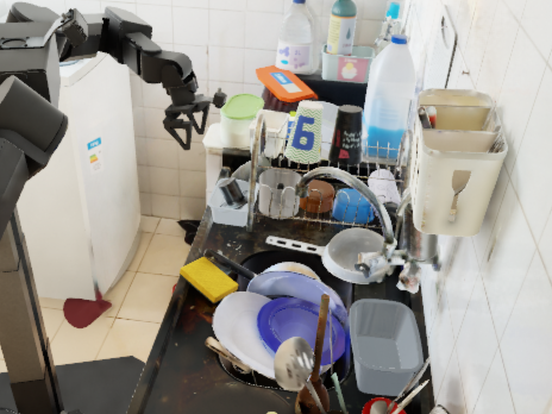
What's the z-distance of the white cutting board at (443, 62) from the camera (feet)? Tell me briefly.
4.4 ft or so.

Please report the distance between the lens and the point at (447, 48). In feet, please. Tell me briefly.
Roughly 4.3 ft.

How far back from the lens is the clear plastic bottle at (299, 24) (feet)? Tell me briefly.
Roughly 7.7 ft.

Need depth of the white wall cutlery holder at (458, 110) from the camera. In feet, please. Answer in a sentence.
The white wall cutlery holder at (458, 110) sits about 2.9 ft away.

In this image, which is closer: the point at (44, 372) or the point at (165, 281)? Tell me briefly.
Looks like the point at (44, 372).

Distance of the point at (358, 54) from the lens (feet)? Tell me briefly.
8.1 ft from the camera.

